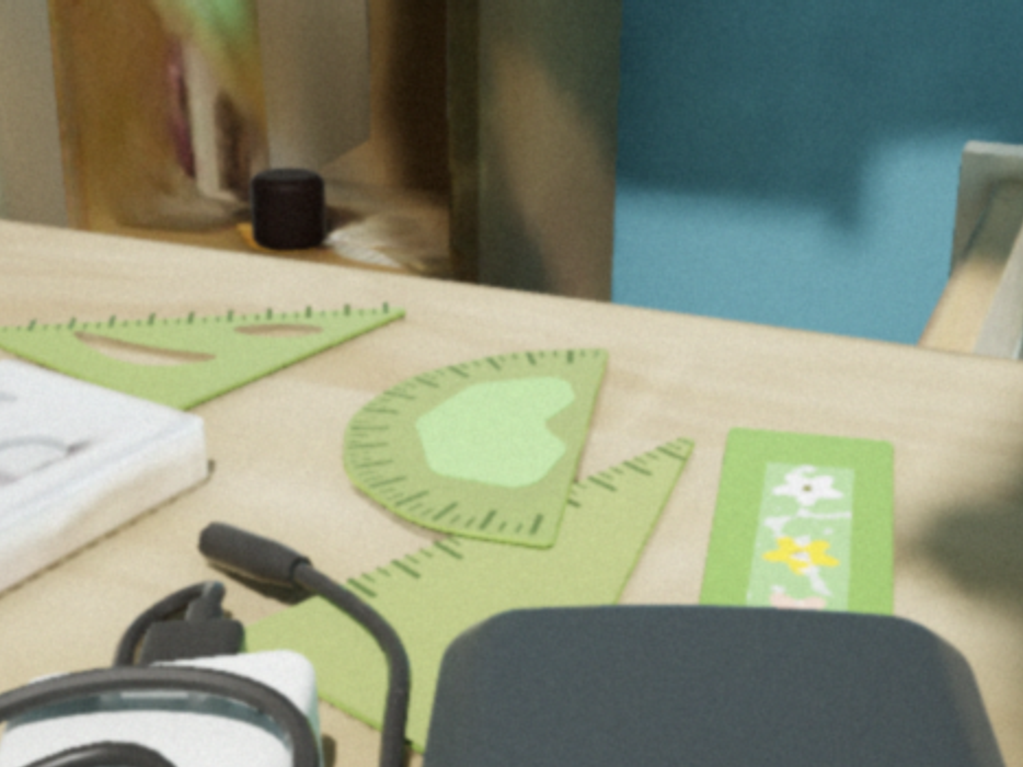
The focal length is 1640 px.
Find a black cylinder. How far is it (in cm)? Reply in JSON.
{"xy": [281, 196], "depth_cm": 155.4}
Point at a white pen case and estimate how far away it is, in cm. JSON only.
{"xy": [5, 502], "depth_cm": 29.2}
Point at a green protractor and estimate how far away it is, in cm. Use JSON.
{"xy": [483, 474], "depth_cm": 32.0}
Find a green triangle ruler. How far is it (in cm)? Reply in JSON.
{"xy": [44, 345], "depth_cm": 38.8}
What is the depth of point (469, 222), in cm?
144.2
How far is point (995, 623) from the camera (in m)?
0.278
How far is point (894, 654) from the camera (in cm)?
23.8
